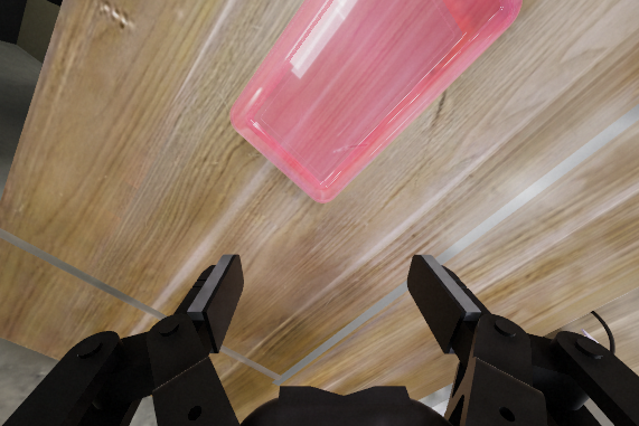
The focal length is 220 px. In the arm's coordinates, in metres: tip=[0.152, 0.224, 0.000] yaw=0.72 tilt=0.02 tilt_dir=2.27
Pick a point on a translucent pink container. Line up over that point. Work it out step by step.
Translucent pink container: at (372, 83)
Spot straight below the gripper: (318, 200)
Error right in the picture: about 0.039 m
Error up in the picture: about 0.093 m
Picture right, in the arm's axes = (cos(yaw), sin(yaw)) = (cos(0.72), sin(0.72)) = (0.752, 0.659)
Picture up, in the arm's axes = (-sin(yaw), cos(yaw)) = (-0.659, 0.752)
Move = error right * picture right + error up * picture up = 0.039 * (0.752, 0.659) + 0.093 * (-0.659, 0.752) = (-0.032, 0.096) m
Target = tip + move = (0.152, 0.224) + (-0.032, 0.096) = (0.120, 0.320) m
Distance to move = sqrt((-0.032)^2 + 0.096^2) = 0.101 m
Lined up before the move (within 0.02 m)? 0.101 >= 0.02, so no
